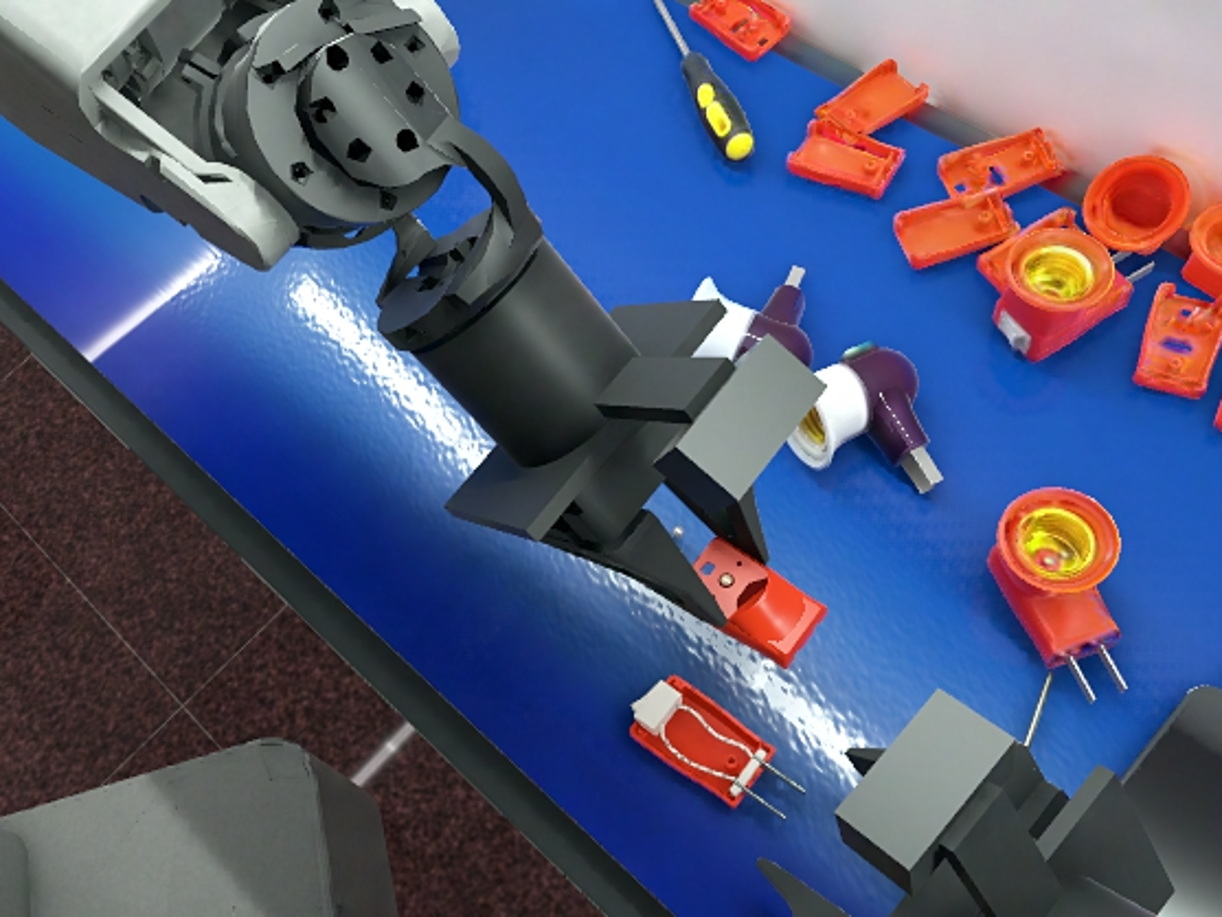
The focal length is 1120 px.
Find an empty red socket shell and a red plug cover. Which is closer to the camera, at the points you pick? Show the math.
Empty red socket shell: at (1119, 213), depth: about 52.5 cm
Red plug cover: at (795, 615), depth: about 42.0 cm
Depths: 42.0 < 52.5
Closer: red plug cover
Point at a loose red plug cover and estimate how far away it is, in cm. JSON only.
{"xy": [1021, 167], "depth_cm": 55.4}
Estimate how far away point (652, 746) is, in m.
0.452
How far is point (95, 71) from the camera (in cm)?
30.1
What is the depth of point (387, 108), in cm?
30.2
